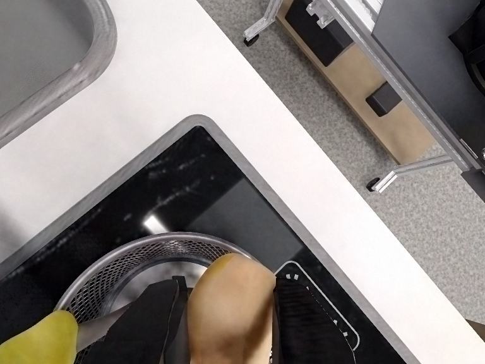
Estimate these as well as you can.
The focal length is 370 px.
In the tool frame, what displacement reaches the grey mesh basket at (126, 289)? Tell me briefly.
It's 0.060 m left, 0.032 m down and 0.077 m forward.

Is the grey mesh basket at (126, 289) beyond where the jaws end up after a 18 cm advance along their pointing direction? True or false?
False.

